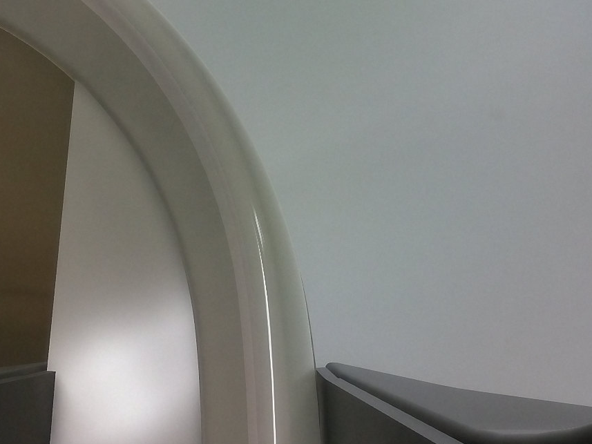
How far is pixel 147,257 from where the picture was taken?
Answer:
0.089 metres
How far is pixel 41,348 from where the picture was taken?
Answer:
0.213 metres
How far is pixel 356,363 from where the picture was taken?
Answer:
0.232 metres
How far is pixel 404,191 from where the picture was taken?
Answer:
0.245 metres
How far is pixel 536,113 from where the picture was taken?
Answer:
0.252 metres
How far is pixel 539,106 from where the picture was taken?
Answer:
0.252 metres
